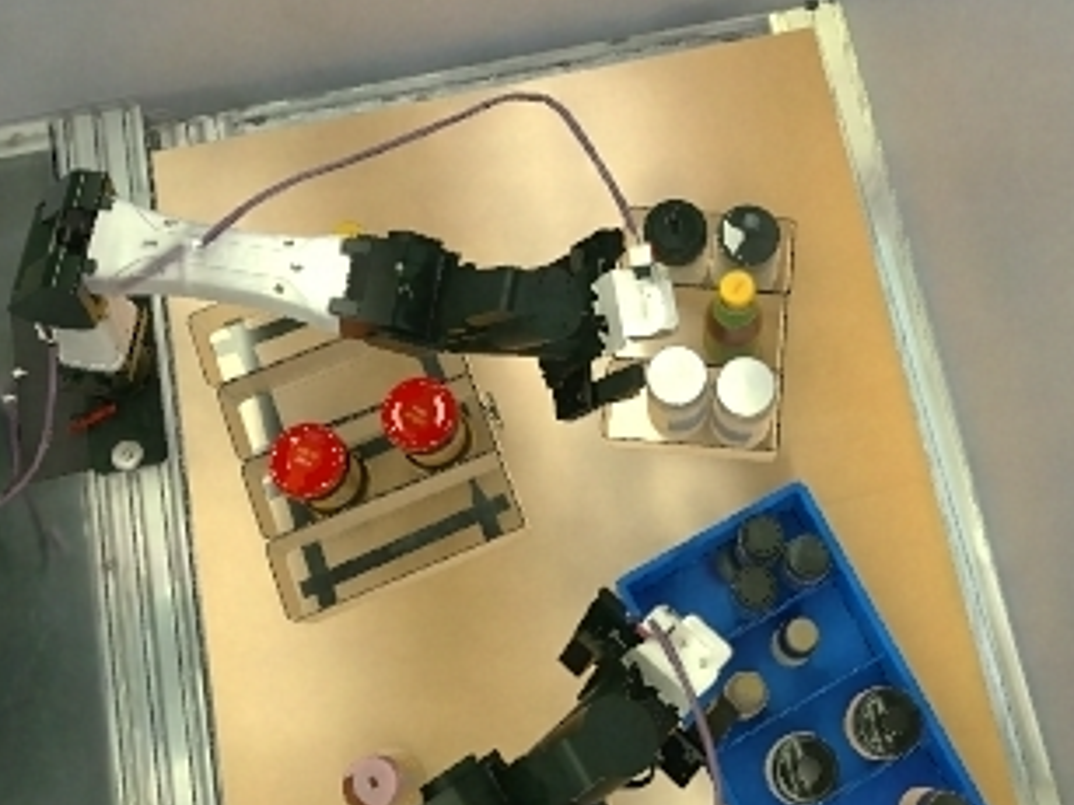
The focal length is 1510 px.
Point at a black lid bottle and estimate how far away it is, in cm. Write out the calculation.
Location: (806, 782)
Endpoints: (766, 770), (839, 770)
Span in pixels = 839 - 766 = 73 px
Actual span: about 6.3 cm
Depth = focal length * actual span / span in pixels = 1510 * 6.3 / 73 = 130.3 cm
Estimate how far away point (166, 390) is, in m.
1.488
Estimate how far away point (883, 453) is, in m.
1.499
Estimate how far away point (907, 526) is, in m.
1.476
